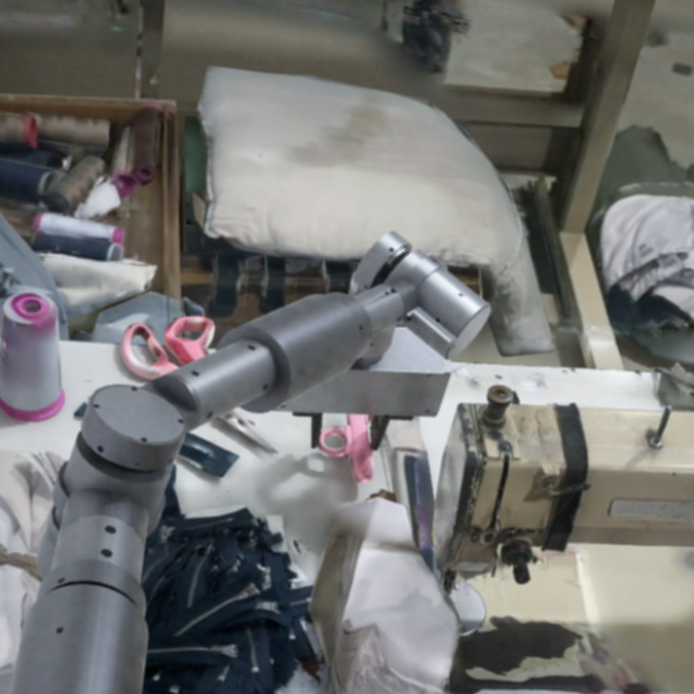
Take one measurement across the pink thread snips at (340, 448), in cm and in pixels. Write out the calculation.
Real size ≈ 5.0 cm
Edges: (317, 448), (371, 448)
Apparent size = 371 - 317 = 54 px
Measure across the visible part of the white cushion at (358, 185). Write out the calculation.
Real size ≈ 49.0 cm
Edges: (198, 121), (530, 254)
Apparent size = √((530 - 198)² + (254 - 121)²) = 358 px
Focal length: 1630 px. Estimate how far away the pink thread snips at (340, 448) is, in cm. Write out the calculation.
Distance = focal length · real size / apparent size = 1630 · 5.0 / 54 = 150.9 cm
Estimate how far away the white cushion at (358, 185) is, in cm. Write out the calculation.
Distance = focal length · real size / apparent size = 1630 · 49.0 / 358 = 223.1 cm
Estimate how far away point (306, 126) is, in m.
2.228
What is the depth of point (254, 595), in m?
1.377
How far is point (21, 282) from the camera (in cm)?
200.7
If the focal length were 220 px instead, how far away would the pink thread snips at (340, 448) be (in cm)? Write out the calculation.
Distance = focal length · real size / apparent size = 220 · 5.0 / 54 = 20.4 cm
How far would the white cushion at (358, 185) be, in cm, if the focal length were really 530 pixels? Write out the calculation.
Distance = focal length · real size / apparent size = 530 · 49.0 / 358 = 72.5 cm
